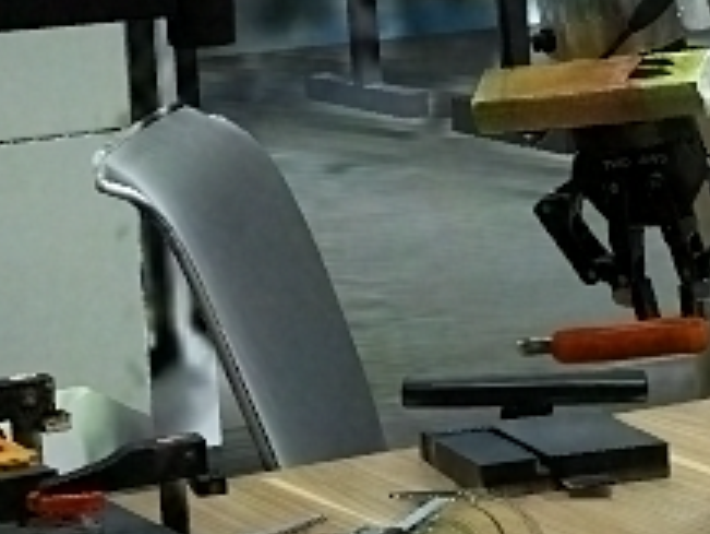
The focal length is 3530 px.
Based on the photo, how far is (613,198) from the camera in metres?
2.038

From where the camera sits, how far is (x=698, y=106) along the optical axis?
6.286 feet

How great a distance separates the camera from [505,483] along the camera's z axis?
2.541 meters

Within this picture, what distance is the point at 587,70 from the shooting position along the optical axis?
77.01 inches

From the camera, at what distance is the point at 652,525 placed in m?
2.441

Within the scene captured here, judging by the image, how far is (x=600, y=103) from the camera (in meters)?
1.934

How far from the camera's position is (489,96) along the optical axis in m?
1.962

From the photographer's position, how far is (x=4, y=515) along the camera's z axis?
195.7 cm

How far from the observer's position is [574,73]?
1957 millimetres
